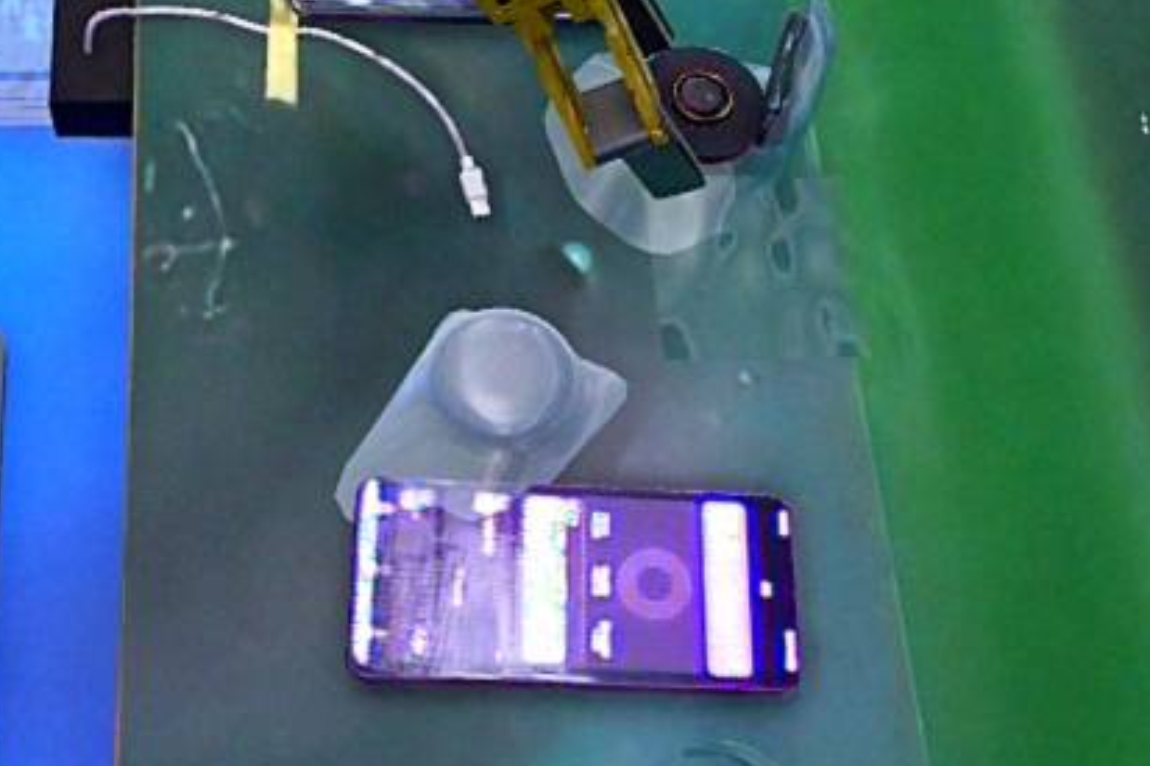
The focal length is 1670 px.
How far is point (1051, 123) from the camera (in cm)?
75.9
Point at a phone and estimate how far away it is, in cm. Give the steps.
Location: (689, 630)
Edges: (351, 579), (796, 599)
Size in the image = √((796 − 351)² + (599 − 579)²) = 445 px
Actual size ≈ 16.5 cm
Depth = focal length × actual size ÷ size in the image = 1670 × 16.5 ÷ 445 = 61.9 cm
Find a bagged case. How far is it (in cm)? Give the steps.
Location: (513, 435)
Edges: (401, 386), (532, 484)
Size in the image = √((532 − 401)² + (484 − 386)²) = 164 px
Actual size ≈ 6.5 cm
Depth = focal length × actual size ÷ size in the image = 1670 × 6.5 ÷ 164 = 66.2 cm
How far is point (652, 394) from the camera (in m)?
0.669
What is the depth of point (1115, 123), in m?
0.764
